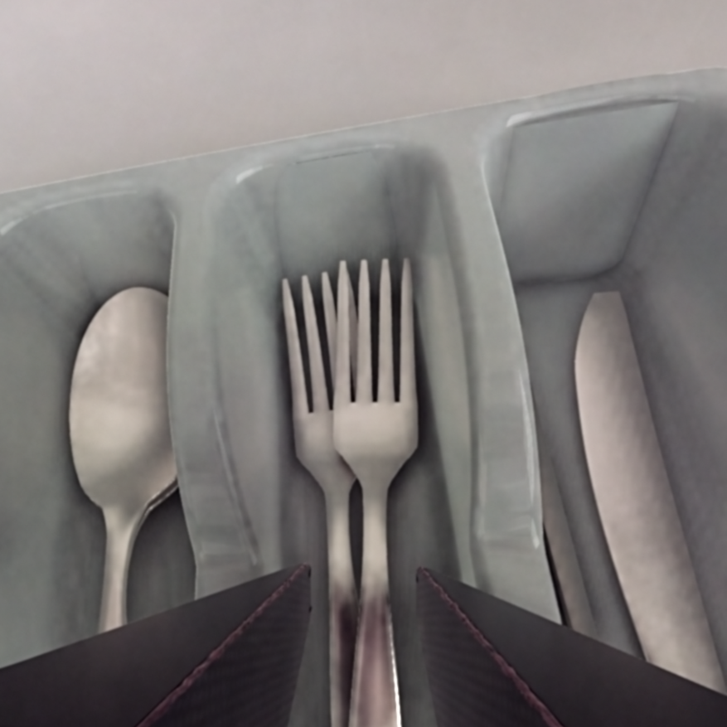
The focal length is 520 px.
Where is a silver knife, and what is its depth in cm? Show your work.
Location: (636, 475)
Edges: (598, 510), (671, 491)
Size in pixels = sqrt((671 - 598)^2 + (510 - 491)^2) = 75 px
Physical size ≈ 1.8 cm
Distance from the camera = focal length * physical size / size in pixels = 520 * 1.8 / 75 = 12.5 cm
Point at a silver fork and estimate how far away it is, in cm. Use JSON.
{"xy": [375, 685], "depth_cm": 10.8}
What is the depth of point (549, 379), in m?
0.15
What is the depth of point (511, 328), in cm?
10.3
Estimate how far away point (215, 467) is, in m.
0.11
